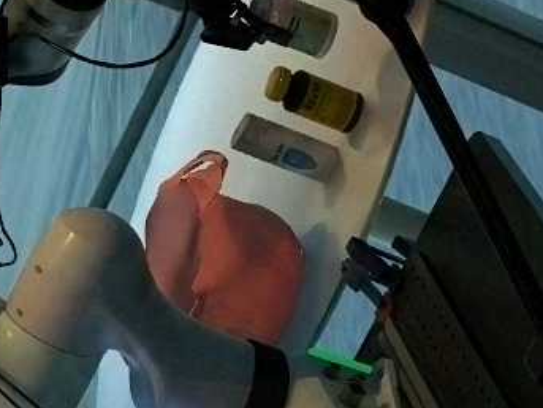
In this photo, of the point at (486,348) and the point at (356,144), the more distant one is the point at (356,144).
The depth of the white container at (303,147) is 3.96 meters.
Along the camera's viewing axis, the bottle at (330,108) is 3.94 meters out.
The straight-line distance between the bottle at (330,108) and the white container at (303,147) is 0.06 meters.
The depth of the point at (513,271) is 3.16 meters.
